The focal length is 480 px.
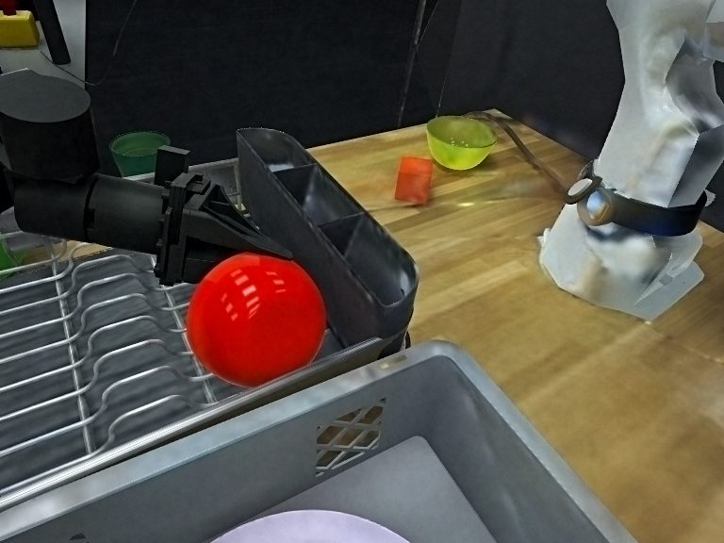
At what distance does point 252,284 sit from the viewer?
0.338 metres

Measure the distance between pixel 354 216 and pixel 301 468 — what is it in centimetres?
21.3

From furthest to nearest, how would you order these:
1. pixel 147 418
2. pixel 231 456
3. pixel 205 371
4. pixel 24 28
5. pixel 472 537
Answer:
pixel 24 28
pixel 205 371
pixel 147 418
pixel 472 537
pixel 231 456

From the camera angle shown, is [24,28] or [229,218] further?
[24,28]

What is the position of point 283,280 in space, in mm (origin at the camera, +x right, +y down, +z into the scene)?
(-58, 7, 348)

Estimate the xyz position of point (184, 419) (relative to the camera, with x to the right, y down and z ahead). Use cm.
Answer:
(-11.1, 9.2, 29.6)

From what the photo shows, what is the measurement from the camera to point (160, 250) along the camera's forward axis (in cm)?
36.4

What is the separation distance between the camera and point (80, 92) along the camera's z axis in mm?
329

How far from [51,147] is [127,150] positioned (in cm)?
37.5

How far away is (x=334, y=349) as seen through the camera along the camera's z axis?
46.1cm

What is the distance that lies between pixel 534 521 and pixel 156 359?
34.2 centimetres

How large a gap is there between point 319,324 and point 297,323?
0.065ft

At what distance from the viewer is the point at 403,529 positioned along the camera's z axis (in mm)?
372

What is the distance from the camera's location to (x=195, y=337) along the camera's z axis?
0.347 m

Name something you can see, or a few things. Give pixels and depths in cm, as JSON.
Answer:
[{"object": "yellow-green bowl", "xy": [455, 146], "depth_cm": 76.7}, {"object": "red-orange block", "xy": [419, 170], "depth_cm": 71.1}, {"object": "red bowl", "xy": [286, 323], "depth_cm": 34.8}]

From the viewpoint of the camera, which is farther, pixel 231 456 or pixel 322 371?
pixel 322 371

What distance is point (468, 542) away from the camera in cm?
36.9

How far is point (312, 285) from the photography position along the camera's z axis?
0.371 metres
